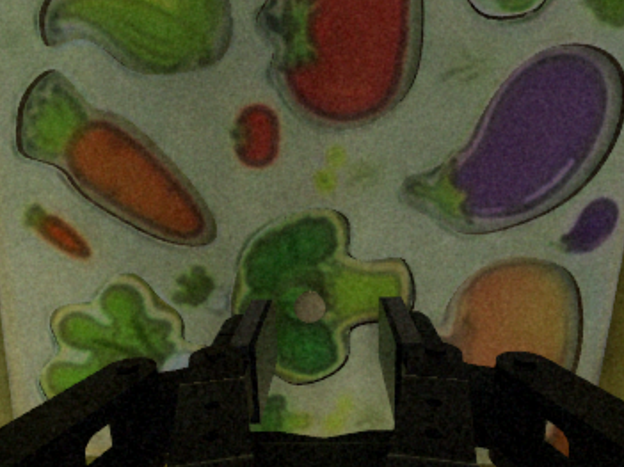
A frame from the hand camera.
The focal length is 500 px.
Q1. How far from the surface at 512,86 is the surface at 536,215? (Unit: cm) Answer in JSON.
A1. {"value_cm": 4.6}

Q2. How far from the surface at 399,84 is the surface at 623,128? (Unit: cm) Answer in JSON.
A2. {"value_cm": 7.7}

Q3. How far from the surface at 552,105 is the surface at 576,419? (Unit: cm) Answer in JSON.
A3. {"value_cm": 12.1}

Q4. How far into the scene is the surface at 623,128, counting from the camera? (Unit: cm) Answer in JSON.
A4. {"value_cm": 16.9}

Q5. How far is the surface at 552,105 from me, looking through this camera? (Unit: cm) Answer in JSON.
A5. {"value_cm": 17.1}

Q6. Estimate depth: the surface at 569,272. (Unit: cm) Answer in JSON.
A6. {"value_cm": 17.8}

